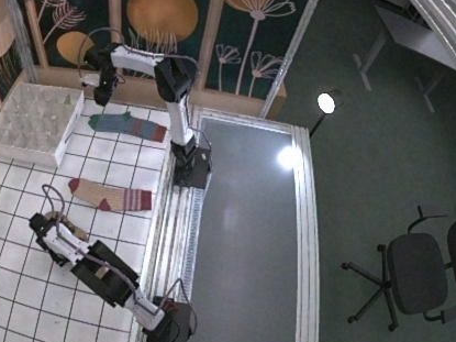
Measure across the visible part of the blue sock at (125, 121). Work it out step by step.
Actual size ~ 31.9 cm
Endpoints: (92, 114), (164, 131)
Apparent size = sqrt((164 - 92)**2 + (131 - 114)**2) = 74 px
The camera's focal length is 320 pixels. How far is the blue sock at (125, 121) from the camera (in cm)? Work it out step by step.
Distance from the camera = focal length * actual size / apparent size = 320 * 31.9 / 74 = 137.9 cm
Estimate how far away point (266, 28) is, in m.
1.03
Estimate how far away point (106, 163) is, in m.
1.19
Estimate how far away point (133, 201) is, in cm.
110.7
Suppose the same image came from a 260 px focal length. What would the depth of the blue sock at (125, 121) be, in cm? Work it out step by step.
Distance from the camera = focal length * actual size / apparent size = 260 * 31.9 / 74 = 112.1 cm
